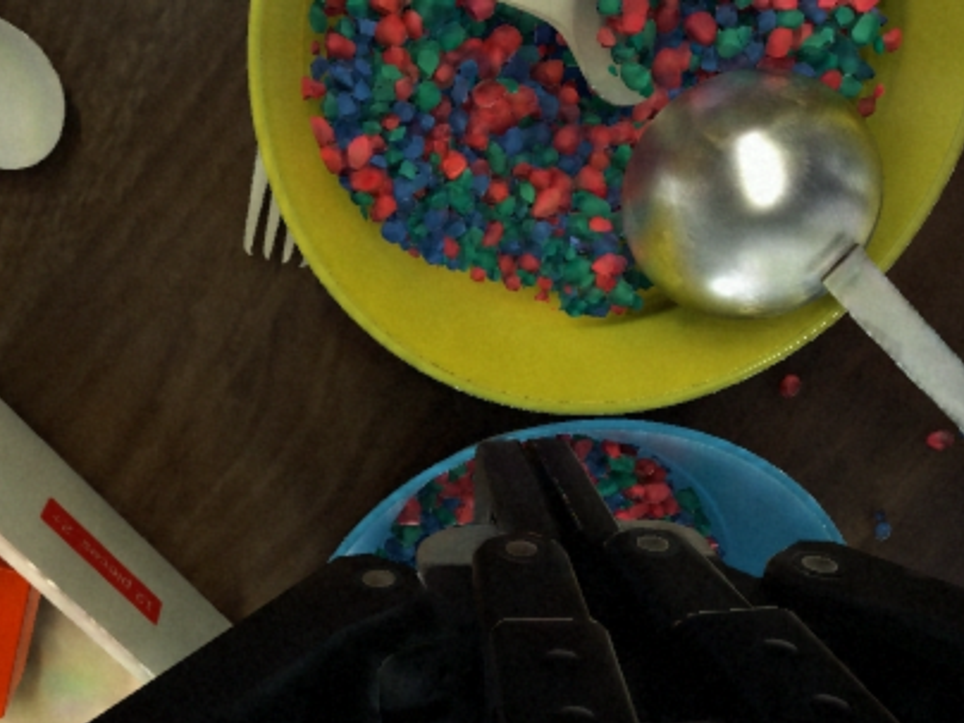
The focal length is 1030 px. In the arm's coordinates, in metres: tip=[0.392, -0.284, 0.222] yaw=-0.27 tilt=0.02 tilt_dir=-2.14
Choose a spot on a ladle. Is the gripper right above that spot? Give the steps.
Ladle: pixel (776, 180)
Going straight down, the gripper lands at: (436, 294)
Gap right in the picture ≈ 0.076 m
Gap up in the picture ≈ 0.037 m
Picture right, in the arm's axes = (cos(yaw), sin(yaw)) = (cos(-0.27), sin(-0.27)) = (0.964, -0.267)
Picture up, in the arm's axes = (-sin(yaw), cos(yaw)) = (0.267, 0.964)
Move = gap right * picture right + gap up * picture up = 0.076 * (0.964, -0.267) + 0.037 * (0.267, 0.964) = (0.083, 0.015) m
Goal = tip + move = (0.392, -0.284) + (0.083, 0.015) = (0.475, -0.269) m
Length of the move = sqrt(0.083^2 + 0.015^2) = 0.084 m
Lined up (within 0.02 m)? 0.084 >= 0.02, so no
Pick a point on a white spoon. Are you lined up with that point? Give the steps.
White spoon: pixel (22, 122)
Going straight down, the gripper lands at: (436, 294)
Gap right in the picture ≈ -0.117 m
Gap up in the picture ≈ 0.044 m
Picture right, in the arm's axes = (cos(yaw), sin(yaw)) = (cos(-0.27), sin(-0.27)) = (0.964, -0.267)
Picture up, in the arm's axes = (-sin(yaw), cos(yaw)) = (0.267, 0.964)
Move = gap right * picture right + gap up * picture up = -0.117 * (0.964, -0.267) + 0.044 * (0.267, 0.964) = (-0.101, 0.074) m
Goal = tip + move = (0.392, -0.284) + (-0.101, 0.074) = (0.291, -0.210) m
Length of the move = sqrt((-0.101)^2 + 0.074^2) = 0.125 m
Lined up (within 0.02 m)? 0.125 >= 0.02, so no
